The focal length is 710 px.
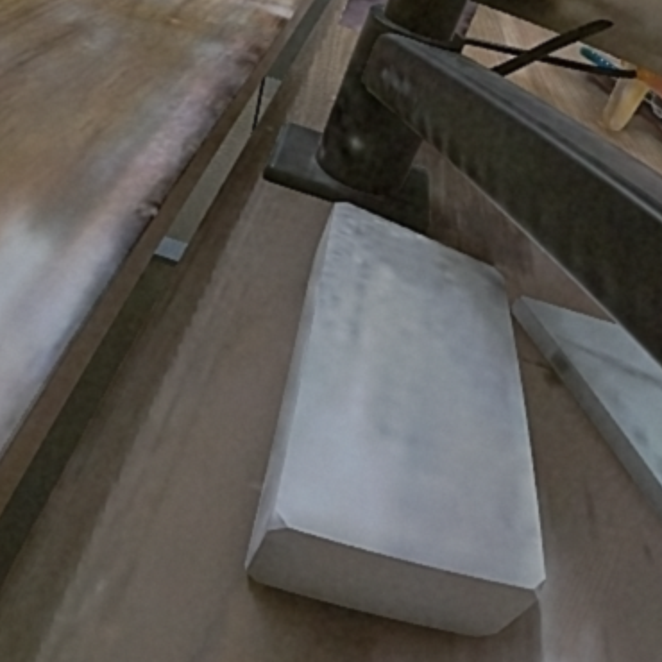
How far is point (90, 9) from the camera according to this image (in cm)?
32.0

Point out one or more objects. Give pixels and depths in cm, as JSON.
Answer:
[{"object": "white flat box", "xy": [457, 507], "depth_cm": 17.8}]

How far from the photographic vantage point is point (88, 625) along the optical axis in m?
0.154

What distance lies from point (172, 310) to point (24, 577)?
11.2 centimetres

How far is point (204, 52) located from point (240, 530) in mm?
233

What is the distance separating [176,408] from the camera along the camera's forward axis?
0.211 m

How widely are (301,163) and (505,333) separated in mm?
143

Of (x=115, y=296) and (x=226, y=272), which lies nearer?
(x=115, y=296)

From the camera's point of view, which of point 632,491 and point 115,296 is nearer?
point 115,296

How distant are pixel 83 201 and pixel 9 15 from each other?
0.156 m

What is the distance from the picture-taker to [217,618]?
0.167 m

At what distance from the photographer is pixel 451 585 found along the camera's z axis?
167mm

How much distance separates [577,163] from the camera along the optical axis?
6.72 inches

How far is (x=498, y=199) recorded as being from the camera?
7.95 inches

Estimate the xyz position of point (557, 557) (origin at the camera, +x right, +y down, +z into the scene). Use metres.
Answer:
(0.073, 0.075, 0.215)

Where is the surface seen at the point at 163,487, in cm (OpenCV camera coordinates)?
(-4.5, 4.4, 19.0)

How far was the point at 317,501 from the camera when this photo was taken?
0.167 m

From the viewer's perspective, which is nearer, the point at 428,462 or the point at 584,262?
the point at 584,262
